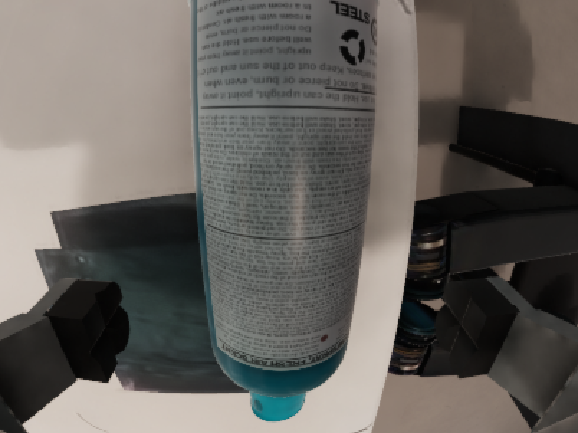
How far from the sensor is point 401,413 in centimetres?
136.2

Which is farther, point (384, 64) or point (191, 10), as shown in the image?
point (384, 64)

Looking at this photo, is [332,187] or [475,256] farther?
[475,256]

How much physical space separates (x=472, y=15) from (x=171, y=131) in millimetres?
1077

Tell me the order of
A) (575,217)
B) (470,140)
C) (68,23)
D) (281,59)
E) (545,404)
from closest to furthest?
(545,404)
(281,59)
(68,23)
(575,217)
(470,140)

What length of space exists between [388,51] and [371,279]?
12.2cm

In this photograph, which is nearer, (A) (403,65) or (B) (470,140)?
(A) (403,65)

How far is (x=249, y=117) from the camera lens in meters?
0.084

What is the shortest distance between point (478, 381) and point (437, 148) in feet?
4.089

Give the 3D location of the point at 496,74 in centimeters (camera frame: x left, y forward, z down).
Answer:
(-67.8, 84.4, -47.0)

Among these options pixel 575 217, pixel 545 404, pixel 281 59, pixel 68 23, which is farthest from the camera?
pixel 575 217

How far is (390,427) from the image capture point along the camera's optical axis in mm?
1404

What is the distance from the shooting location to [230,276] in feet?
0.340

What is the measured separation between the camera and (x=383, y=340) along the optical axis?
0.640 feet

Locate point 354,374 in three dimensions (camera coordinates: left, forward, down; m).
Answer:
(-0.047, 0.205, 0.109)

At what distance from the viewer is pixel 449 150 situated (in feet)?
3.026

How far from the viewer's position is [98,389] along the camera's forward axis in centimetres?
20.2

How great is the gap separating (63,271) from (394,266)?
0.652ft

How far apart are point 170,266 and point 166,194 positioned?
0.041 m

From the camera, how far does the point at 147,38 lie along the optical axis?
0.127 metres

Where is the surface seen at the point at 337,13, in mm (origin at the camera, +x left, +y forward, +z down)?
(-14, 76, -55)

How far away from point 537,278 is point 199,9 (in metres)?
0.786

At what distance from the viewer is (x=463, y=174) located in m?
0.955
